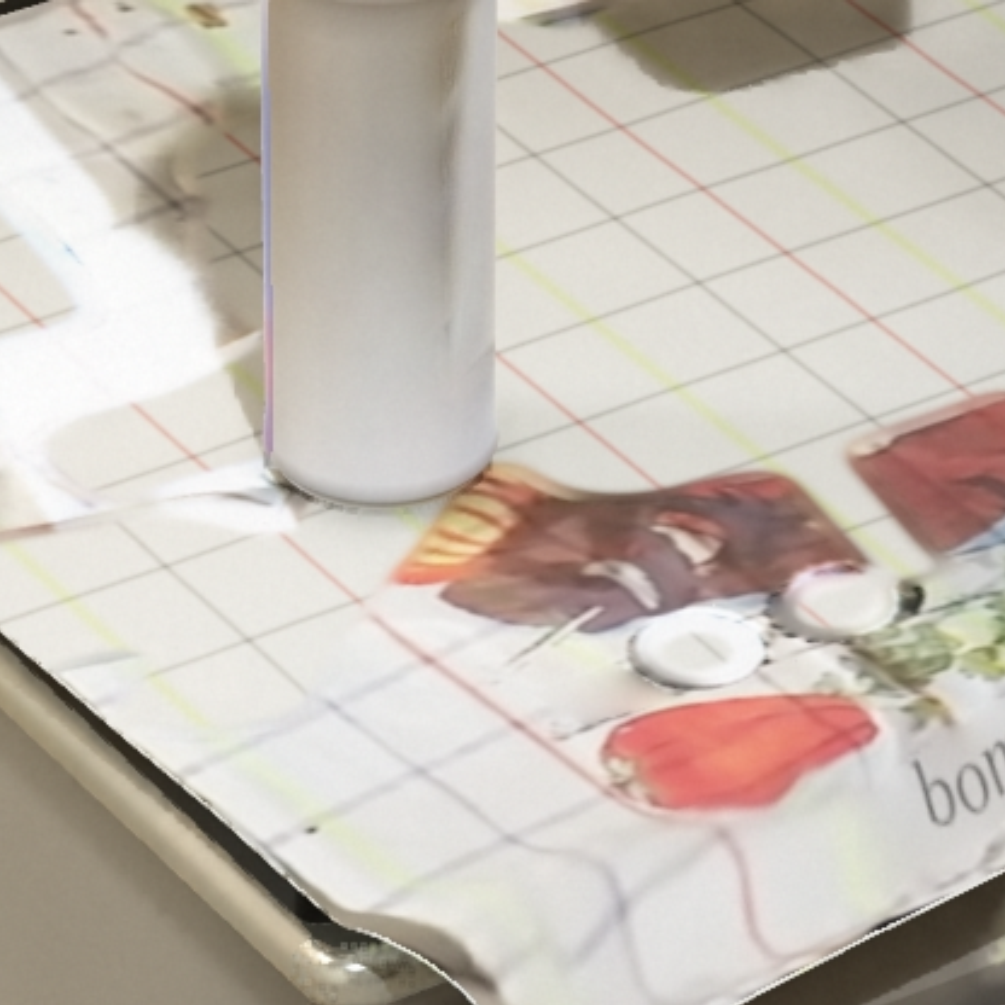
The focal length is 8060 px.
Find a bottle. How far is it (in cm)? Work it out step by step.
Position in the image: (339, 194)
Edges: (263, 255), (495, 253)
Span in the image = √((495 - 263)² + (255 - 253)²) = 232 px
Real span ≈ 6.1 cm
Distance from the camera = focal length · real span / span in the image = 8060 · 6.1 / 232 = 211.9 cm
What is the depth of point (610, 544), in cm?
215.3
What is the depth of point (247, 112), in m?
2.341
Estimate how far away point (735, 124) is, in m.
2.334
